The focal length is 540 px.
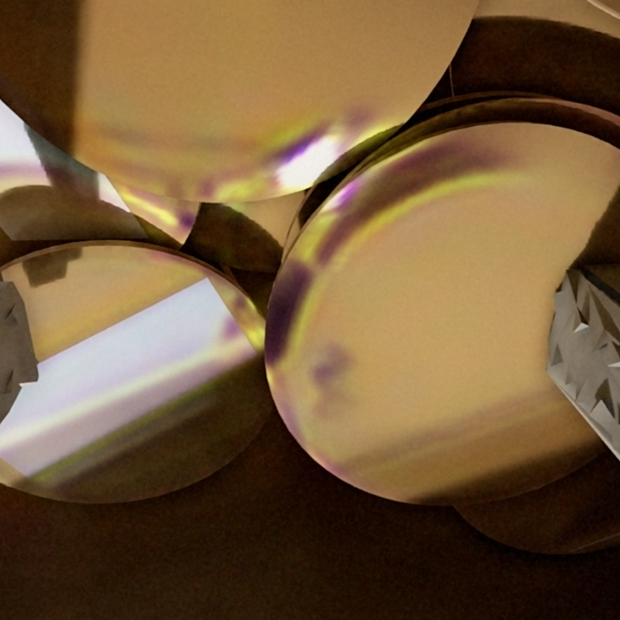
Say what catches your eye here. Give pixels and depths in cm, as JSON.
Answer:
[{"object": "tan disc", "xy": [397, 264], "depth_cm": 6.6}]

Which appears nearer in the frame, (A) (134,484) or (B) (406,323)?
(B) (406,323)

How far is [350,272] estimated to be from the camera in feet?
0.22

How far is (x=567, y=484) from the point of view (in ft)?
0.29

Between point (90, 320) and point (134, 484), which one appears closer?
point (90, 320)

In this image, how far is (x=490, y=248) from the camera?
0.215 ft

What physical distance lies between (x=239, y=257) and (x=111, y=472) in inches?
1.88

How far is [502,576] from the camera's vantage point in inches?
3.80

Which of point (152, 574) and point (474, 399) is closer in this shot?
point (474, 399)

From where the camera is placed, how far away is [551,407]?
0.08 m

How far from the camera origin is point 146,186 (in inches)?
2.59

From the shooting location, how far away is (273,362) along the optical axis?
0.07 metres

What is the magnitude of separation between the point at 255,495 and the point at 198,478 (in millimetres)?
15

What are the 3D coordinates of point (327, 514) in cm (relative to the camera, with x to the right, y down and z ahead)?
(0.4, 4.2, 11.1)

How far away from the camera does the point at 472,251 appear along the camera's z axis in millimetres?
65

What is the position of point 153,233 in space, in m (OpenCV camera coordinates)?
(-0.024, -0.012, 0.081)

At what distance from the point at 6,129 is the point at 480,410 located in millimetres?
76

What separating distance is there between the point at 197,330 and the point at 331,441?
29 mm
